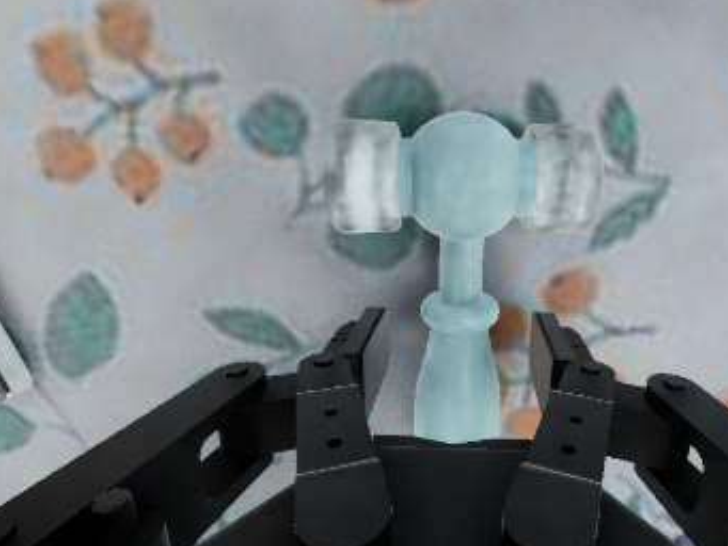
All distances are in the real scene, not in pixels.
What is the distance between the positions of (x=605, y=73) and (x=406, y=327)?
0.112m

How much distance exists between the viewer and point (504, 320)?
0.547 ft

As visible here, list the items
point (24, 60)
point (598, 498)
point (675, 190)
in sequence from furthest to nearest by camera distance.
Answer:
point (24, 60) > point (675, 190) > point (598, 498)

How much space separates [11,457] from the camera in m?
0.234

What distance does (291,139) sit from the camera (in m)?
0.167

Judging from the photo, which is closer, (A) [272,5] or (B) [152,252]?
(A) [272,5]

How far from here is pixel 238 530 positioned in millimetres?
73

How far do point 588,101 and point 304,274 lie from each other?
0.116m

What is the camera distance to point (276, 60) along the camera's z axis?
160 mm

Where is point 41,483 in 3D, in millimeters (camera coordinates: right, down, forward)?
(-48, 33, 87)

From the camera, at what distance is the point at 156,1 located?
6.46 inches

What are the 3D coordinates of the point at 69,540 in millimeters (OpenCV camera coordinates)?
(-40, 39, 79)

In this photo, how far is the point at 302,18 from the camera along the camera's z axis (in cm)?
15.4

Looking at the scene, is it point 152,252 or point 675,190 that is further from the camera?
point 152,252

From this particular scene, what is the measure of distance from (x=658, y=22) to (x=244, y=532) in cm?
16.8

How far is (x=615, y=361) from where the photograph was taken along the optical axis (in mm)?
161

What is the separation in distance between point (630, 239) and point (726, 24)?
73 millimetres
